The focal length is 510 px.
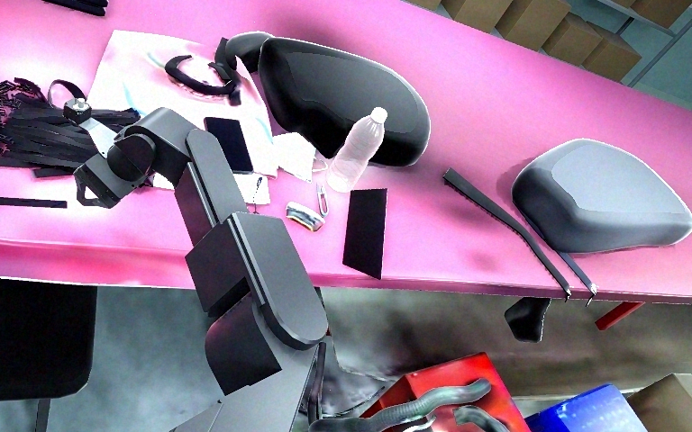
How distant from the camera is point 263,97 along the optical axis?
1274 millimetres

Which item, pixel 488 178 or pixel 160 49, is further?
pixel 488 178

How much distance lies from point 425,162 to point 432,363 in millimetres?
663

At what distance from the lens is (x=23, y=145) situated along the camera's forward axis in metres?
0.847

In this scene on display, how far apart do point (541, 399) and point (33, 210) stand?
1567mm

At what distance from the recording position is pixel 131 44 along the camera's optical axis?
1.163 metres

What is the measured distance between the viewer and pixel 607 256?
1.510 meters

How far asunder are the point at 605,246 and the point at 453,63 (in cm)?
94.6

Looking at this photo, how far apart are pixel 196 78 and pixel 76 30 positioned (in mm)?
275

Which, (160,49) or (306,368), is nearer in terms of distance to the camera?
(306,368)

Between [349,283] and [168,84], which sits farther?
[168,84]

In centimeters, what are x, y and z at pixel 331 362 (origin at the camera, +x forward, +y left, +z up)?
(171.7, 5.0, -49.5)

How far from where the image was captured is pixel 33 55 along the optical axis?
3.336ft

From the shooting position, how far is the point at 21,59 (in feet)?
3.259

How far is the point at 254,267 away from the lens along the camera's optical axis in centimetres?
52.6

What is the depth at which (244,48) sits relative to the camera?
1.291 meters

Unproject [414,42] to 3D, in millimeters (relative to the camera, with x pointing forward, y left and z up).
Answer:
(1981, -265, 676)

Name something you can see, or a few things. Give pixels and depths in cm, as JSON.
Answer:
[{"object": "dark rounded shell", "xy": [583, 208], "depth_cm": 137.3}, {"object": "black rounded panel", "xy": [323, 89], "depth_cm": 126.9}, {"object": "wide black strip", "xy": [370, 235], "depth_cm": 109.3}, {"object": "clear water bottle", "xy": [358, 143], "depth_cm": 105.6}]
